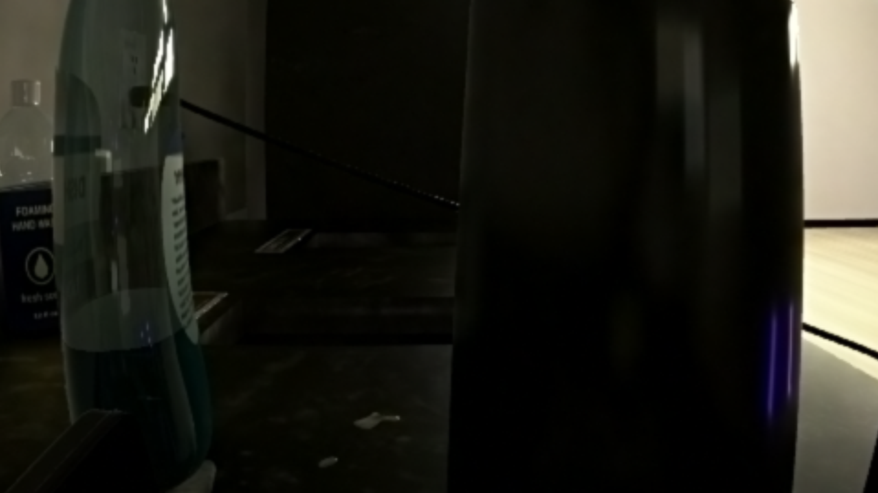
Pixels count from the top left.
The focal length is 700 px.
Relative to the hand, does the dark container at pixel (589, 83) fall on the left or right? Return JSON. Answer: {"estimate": "right"}
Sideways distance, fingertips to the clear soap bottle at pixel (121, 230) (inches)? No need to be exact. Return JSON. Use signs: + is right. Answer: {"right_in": -5}
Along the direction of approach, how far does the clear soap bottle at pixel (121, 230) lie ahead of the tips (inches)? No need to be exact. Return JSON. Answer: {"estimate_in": 5}
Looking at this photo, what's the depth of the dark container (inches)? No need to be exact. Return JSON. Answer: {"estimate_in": 4}
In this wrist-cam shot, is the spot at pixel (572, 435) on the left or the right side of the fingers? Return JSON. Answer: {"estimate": "right"}
